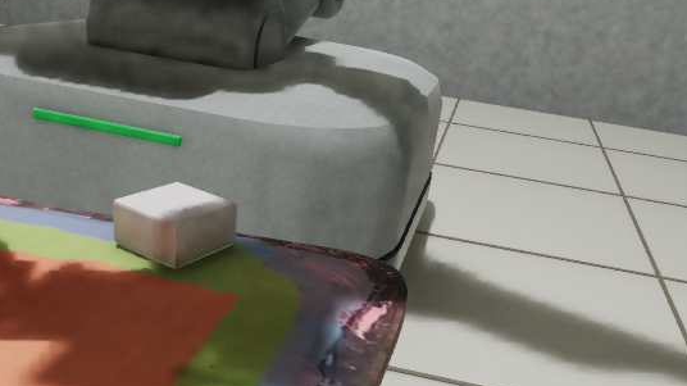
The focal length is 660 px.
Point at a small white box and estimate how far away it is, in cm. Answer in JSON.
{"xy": [204, 225], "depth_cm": 34.1}
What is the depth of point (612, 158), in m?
1.665
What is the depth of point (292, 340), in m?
0.291
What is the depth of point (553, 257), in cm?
105.7
